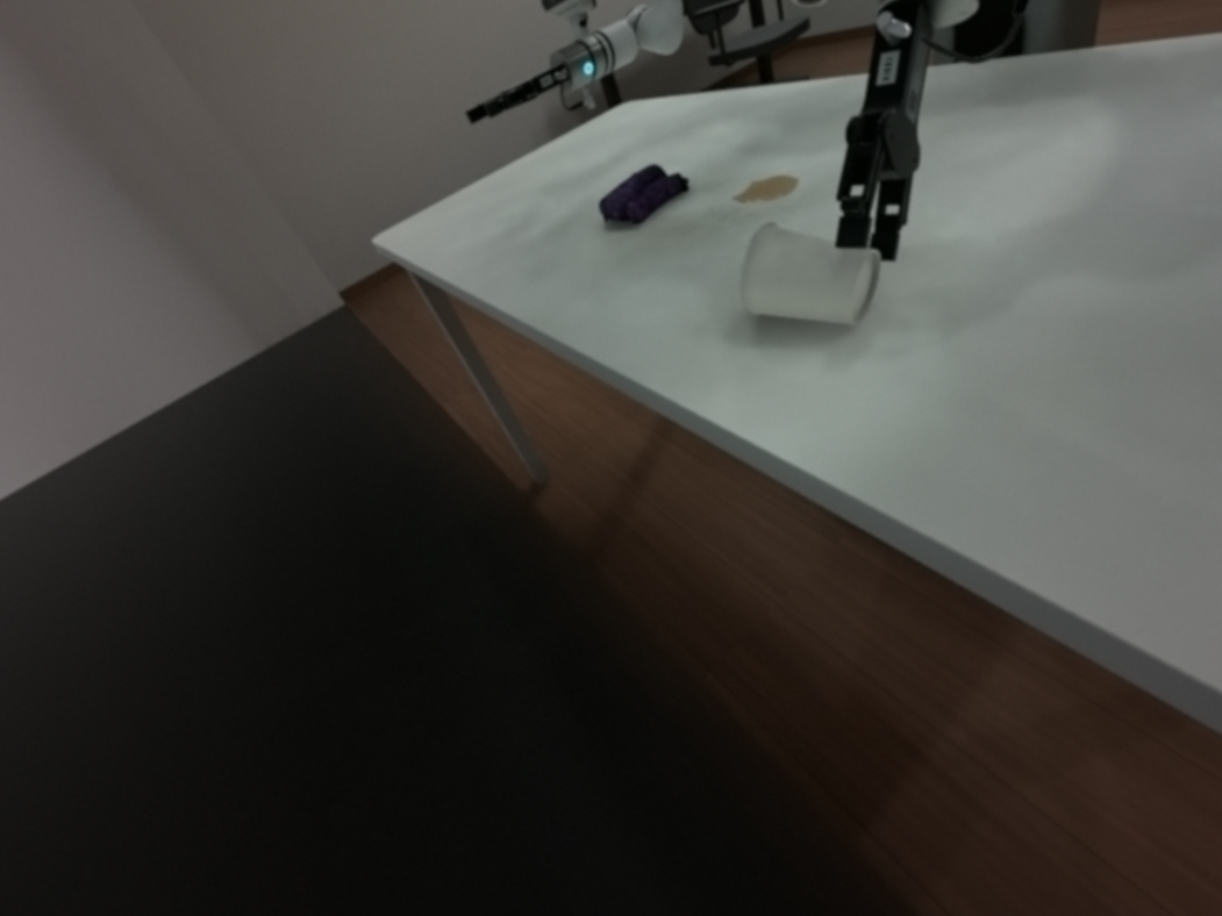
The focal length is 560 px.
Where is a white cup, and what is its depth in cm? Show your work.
Position in the image: (767, 274)
Opposite edges: (740, 263), (872, 299)
Apparent size = √((872 - 740)² + (299 - 263)²) = 137 px
True size ≈ 10.1 cm
Depth = focal length × true size / apparent size = 560 × 10.1 / 137 = 41.3 cm
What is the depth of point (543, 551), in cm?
133.9
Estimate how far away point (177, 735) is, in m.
1.284
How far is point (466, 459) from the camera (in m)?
1.734
